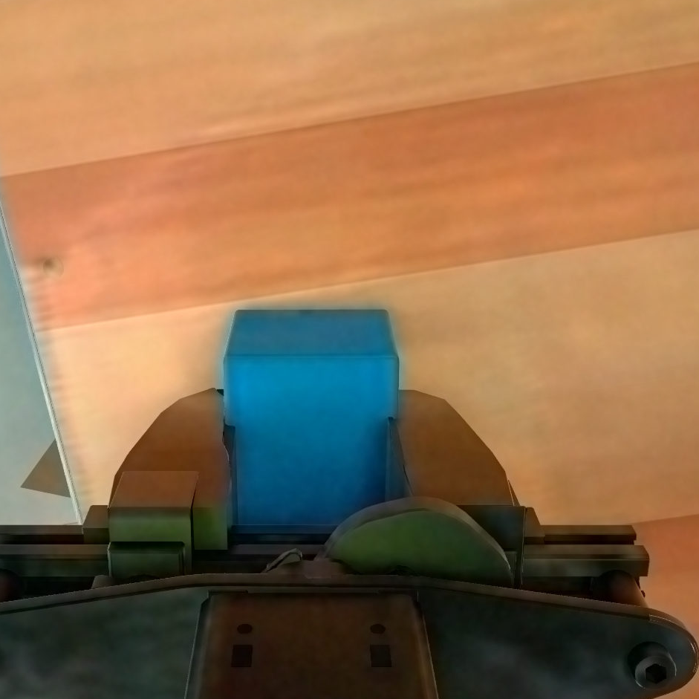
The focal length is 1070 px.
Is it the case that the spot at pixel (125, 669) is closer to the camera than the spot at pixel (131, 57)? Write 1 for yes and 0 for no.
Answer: 1
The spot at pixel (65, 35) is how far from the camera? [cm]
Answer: ~19.0 cm
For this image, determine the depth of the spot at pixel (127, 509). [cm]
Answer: ~15.1 cm
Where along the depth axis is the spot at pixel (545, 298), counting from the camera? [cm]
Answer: ~20.8 cm
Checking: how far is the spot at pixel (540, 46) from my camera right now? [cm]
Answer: ~19.3 cm
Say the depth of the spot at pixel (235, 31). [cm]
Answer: ~19.1 cm
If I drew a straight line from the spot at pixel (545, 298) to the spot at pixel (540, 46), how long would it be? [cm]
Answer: ~4.6 cm
